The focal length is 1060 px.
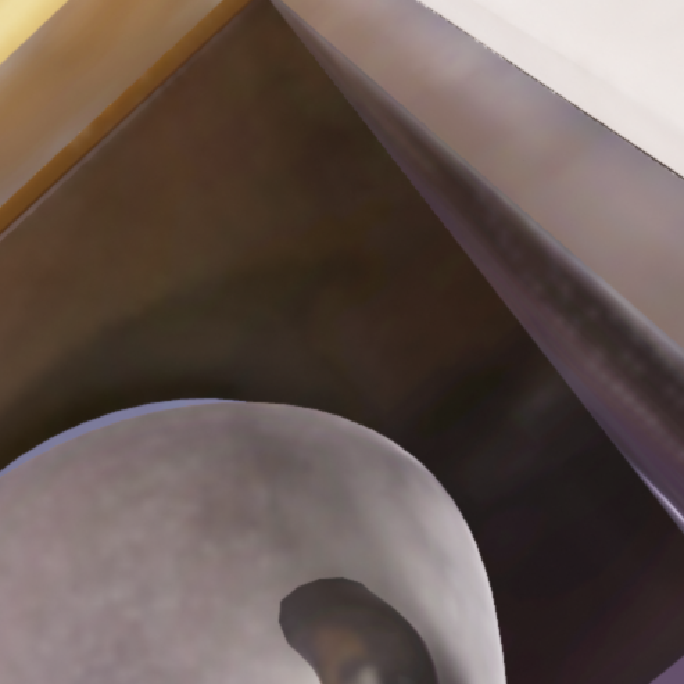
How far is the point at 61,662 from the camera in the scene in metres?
0.156

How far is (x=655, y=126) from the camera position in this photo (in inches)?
3.69

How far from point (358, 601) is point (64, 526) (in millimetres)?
48

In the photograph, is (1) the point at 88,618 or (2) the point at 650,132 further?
(1) the point at 88,618

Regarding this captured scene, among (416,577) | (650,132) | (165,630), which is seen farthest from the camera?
(416,577)

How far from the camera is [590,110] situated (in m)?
0.107

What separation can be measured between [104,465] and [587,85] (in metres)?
0.105

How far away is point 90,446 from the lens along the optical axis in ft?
0.583

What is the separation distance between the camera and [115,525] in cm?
16.6

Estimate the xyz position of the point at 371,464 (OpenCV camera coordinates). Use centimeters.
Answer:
(0.5, 2.2, 19.0)

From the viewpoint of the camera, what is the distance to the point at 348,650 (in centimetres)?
14.7

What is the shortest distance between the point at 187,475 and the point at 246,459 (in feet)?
0.034

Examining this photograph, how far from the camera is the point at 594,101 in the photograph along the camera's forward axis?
0.104m

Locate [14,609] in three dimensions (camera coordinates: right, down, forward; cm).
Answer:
(-5.0, 4.1, 16.1)

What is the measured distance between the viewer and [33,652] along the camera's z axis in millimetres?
158

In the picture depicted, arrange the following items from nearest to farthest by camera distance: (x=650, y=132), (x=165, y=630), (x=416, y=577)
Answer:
(x=650, y=132)
(x=165, y=630)
(x=416, y=577)

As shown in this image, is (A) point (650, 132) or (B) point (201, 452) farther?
(B) point (201, 452)

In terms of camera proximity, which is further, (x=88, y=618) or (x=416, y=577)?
(x=416, y=577)

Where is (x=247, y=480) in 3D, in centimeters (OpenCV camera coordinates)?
(-1.6, 2.3, 17.3)

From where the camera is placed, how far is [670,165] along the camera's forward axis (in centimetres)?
9.8

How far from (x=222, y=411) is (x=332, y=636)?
0.051 m
